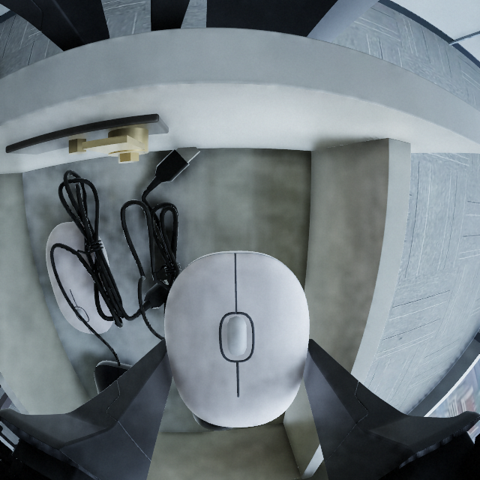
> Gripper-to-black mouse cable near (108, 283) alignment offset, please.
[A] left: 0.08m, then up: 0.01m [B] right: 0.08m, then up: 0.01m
A
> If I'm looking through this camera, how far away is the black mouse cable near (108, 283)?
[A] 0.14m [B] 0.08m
A
